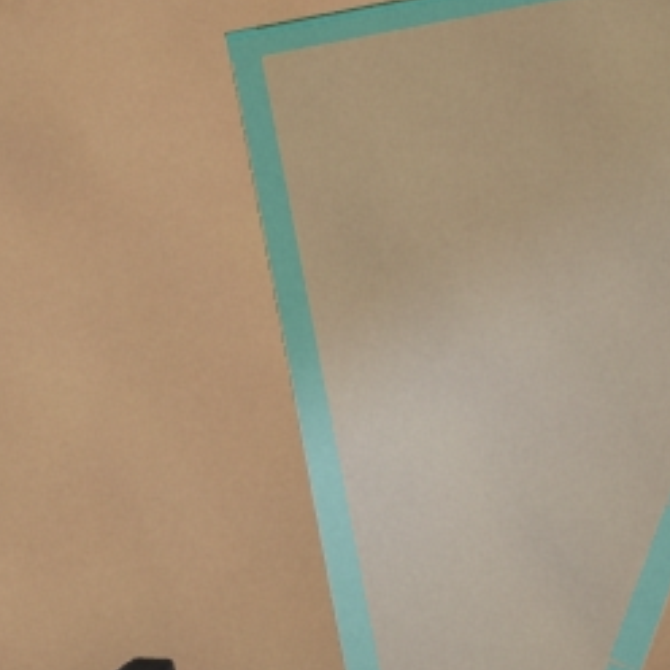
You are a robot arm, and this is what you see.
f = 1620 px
- pixel (104, 390) z distance from camera: 0.125 meters.
- pixel (266, 363) / pixel (1, 266) distance: 0.022 meters.
- pixel (14, 614) to pixel (149, 160) straight line: 0.036 meters.
- lens-to-pixel (149, 220) distance: 0.127 meters.
- pixel (1, 266) distance to camera: 0.127 meters.
